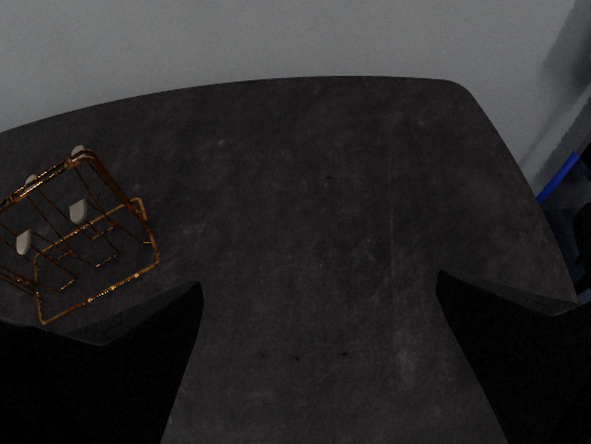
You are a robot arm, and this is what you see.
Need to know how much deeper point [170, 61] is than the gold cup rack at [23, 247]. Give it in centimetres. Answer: 31.0
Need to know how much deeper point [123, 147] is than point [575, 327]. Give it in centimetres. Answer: 47.5
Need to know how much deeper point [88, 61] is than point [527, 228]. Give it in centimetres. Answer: 11.3
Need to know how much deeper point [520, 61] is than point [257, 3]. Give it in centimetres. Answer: 7.6
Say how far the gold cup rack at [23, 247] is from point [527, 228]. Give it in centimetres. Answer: 68.8
